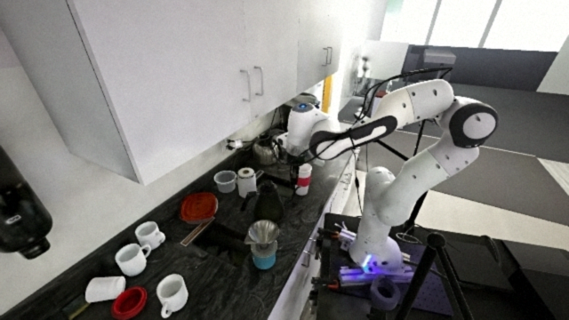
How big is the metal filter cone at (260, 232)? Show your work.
Physical span ≈ 10.9 cm
Opposite edges: (248, 232), (278, 232)
Span in the image = 278 - 248 = 30 px
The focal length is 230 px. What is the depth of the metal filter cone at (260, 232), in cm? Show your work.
Distance = focal length * physical span / span in the image = 230 * 10.9 / 30 = 83.6 cm
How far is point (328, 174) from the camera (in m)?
1.40
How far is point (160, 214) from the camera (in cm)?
100.2
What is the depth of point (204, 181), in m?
1.20
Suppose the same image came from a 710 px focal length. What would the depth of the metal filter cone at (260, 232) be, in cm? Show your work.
Distance = focal length * physical span / span in the image = 710 * 10.9 / 30 = 258.0 cm
